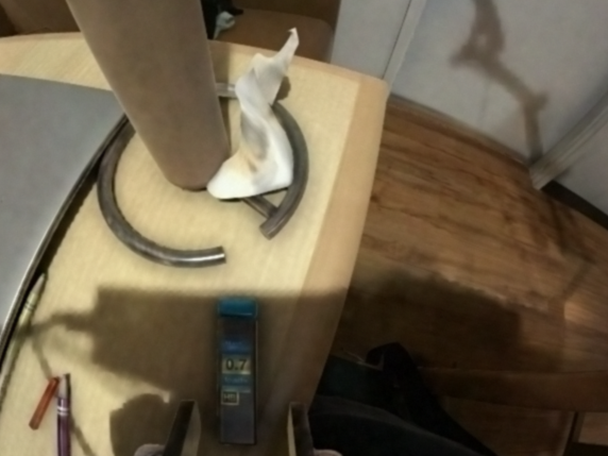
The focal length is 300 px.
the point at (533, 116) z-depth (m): 0.996
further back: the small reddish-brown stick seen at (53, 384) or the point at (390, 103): point at (390, 103)
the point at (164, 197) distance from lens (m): 0.168
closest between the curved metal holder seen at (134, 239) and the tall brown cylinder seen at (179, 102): tall brown cylinder
